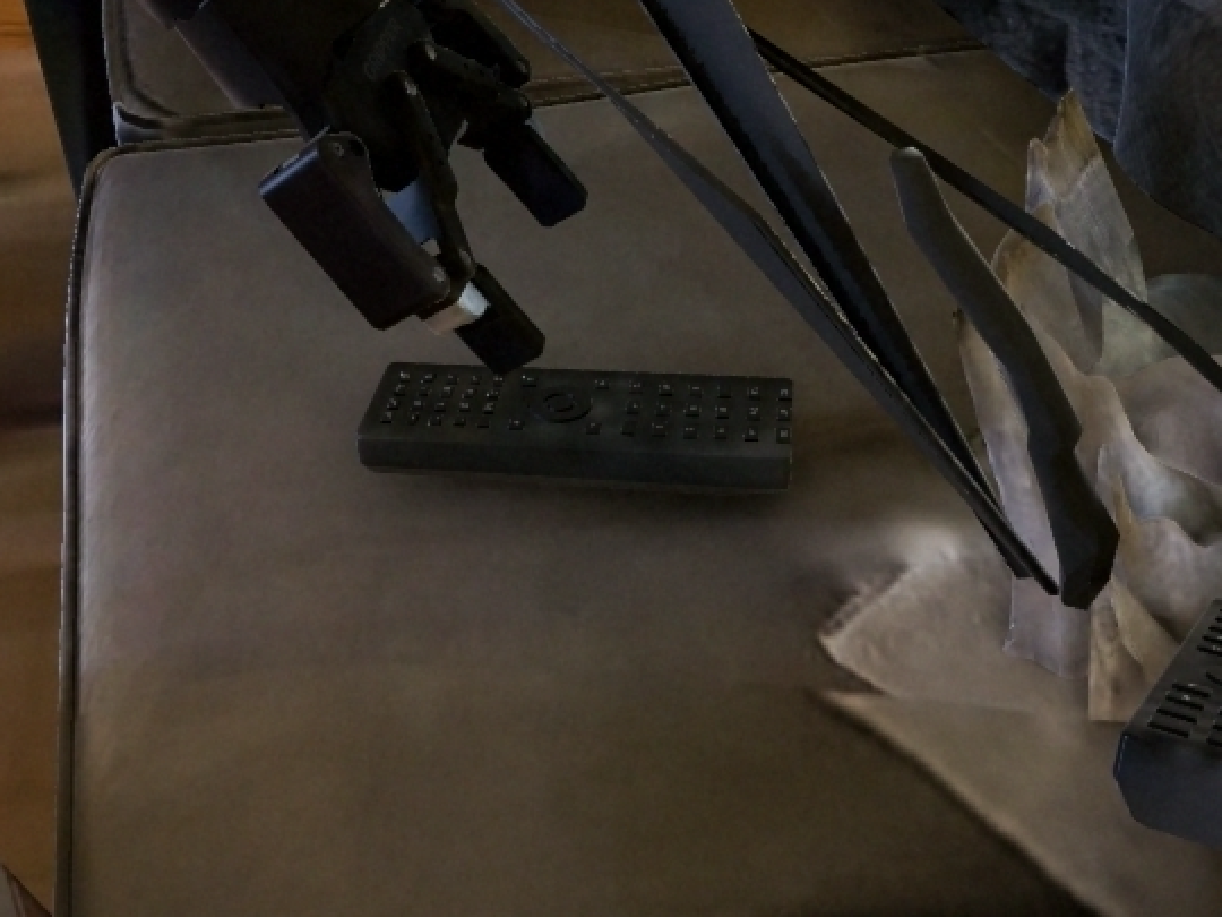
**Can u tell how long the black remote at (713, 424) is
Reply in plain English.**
15.8 cm or so.

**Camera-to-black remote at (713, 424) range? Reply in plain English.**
Close to 52.8 cm.

